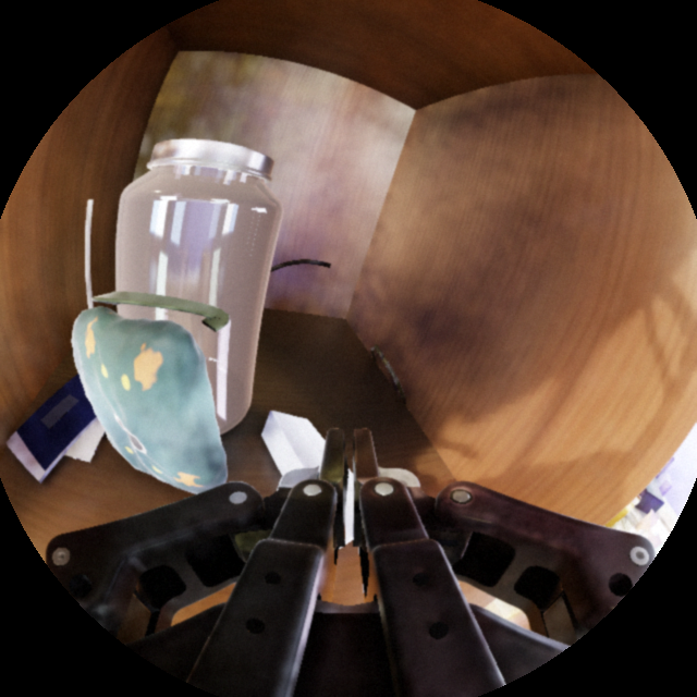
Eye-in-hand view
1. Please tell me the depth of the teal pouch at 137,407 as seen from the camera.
about 6.7cm
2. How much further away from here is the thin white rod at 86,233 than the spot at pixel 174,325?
about 3.7cm
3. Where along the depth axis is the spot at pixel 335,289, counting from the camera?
about 36.8cm
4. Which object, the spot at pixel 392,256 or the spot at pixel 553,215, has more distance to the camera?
the spot at pixel 392,256
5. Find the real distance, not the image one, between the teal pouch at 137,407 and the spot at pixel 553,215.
about 23.8cm
